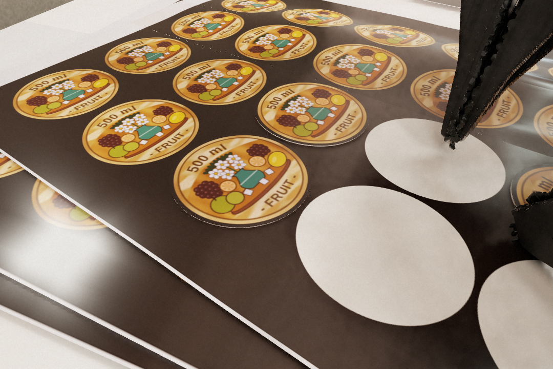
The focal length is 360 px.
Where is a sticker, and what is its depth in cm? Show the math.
Pixel: (236, 191)
Endpoints: (168, 180), (311, 180)
Apparent size = 311 - 168 = 143 px
Actual size ~ 6.3 cm
Depth = focal length * actual size / apparent size = 360 * 6.3 / 143 = 15.9 cm
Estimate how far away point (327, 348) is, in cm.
10.8
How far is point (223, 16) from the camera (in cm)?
30.8
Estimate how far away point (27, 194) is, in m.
0.157
